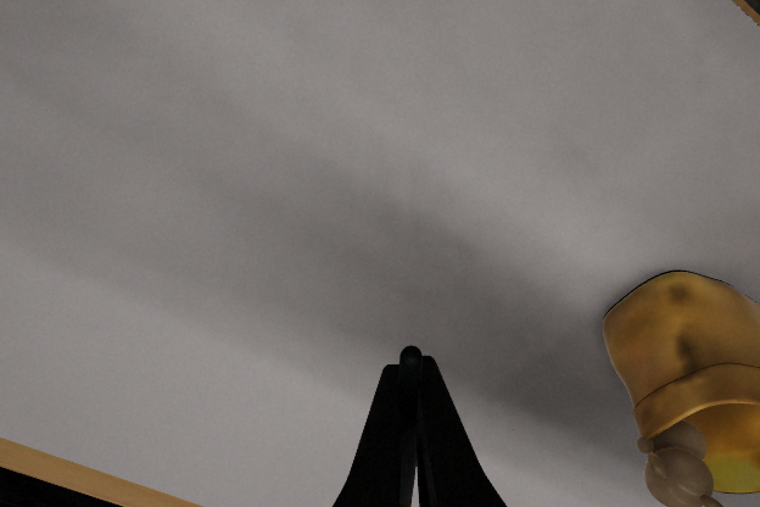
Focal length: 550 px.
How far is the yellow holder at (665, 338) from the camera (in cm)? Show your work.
Physical span ~ 11.1 cm
Edges: (652, 277), (759, 492)
Apparent span = sqrt((759 - 652)**2 + (492 - 277)**2) = 240 px
Depth = focal length * physical span / apparent span = 550 * 11.1 / 240 = 25.4 cm
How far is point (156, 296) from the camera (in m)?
0.309
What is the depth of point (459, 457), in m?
0.085
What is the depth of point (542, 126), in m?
0.230
